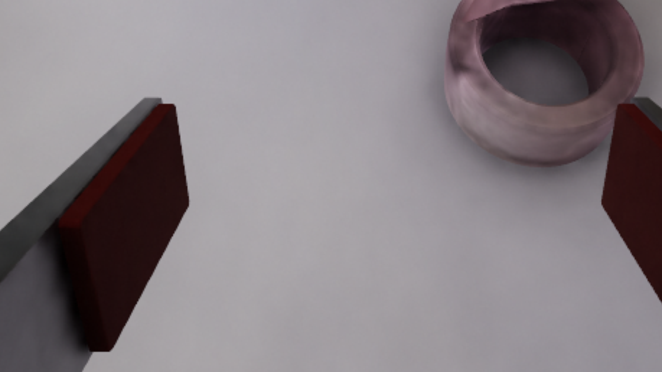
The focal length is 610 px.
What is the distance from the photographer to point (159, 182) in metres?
0.114

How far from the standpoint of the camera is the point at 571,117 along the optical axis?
0.177 meters

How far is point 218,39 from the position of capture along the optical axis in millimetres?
236

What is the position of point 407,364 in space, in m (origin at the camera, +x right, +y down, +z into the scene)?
(0.024, 0.052, 0.190)

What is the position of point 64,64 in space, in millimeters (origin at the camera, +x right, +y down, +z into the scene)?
(-102, -48, 241)

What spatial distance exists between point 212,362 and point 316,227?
0.168 ft

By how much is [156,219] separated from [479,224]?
0.389 feet

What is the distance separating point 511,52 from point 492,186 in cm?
5.4

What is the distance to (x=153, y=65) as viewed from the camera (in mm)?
236

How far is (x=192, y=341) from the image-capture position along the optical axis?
0.201m

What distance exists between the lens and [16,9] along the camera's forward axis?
253 mm

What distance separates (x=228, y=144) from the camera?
0.725 ft

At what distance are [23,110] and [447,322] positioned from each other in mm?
172

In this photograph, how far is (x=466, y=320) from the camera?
192mm

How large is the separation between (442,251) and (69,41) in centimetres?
16.5

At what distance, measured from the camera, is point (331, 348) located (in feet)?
0.638

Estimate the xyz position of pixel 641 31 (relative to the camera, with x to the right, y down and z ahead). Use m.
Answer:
(0.118, -0.058, 0.216)
